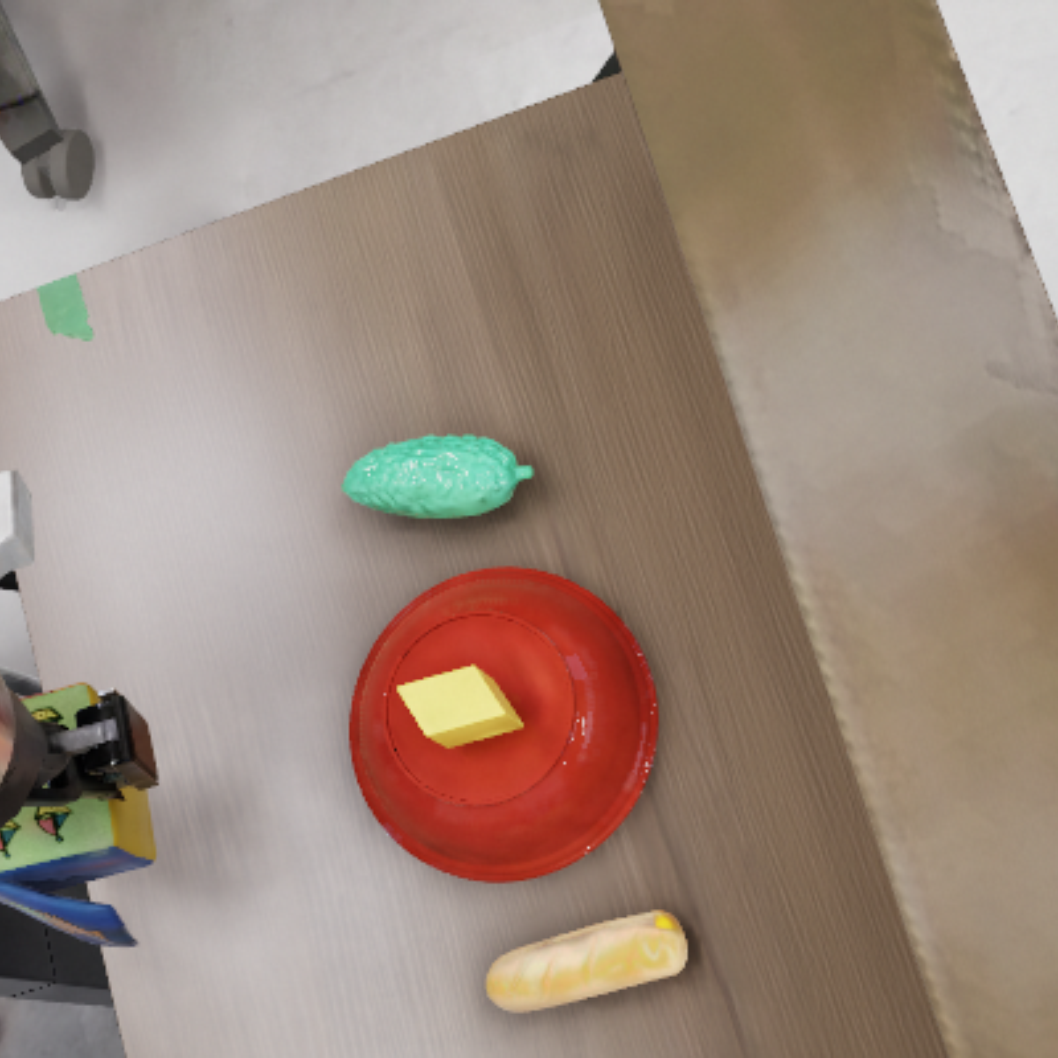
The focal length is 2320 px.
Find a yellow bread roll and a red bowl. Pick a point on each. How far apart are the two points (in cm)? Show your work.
Yellow bread roll: at (564, 966), depth ≈ 111.0 cm
Red bowl: at (450, 808), depth ≈ 111.3 cm
Gap across the image ≈ 9.3 cm
Depth gap = 111.3 - 111.0 = 0.3 cm
Straight-line distance = √(gap across the image² + depth gap²) = √(9.3² + 0.3²) = 9.3 cm
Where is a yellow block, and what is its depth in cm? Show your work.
Position in the image: (440, 707)
Edges: (416, 719), (502, 695)
Apparent size = √((502 - 416)² + (719 - 695)²) = 89 px
Physical size ≈ 4.2 cm
Distance = focal length · physical size / apparent size = 2320 · 4.2 / 89 = 109.5 cm
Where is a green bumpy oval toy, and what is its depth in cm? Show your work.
Position in the image: (406, 469)
Edges: (346, 476), (530, 476)
Apparent size = 530 - 346 = 184 px
Physical size ≈ 9.5 cm
Distance = focal length · physical size / apparent size = 2320 · 9.5 / 184 = 119.8 cm
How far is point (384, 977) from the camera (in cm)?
115.1
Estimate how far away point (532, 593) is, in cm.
114.7
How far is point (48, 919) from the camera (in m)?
1.077
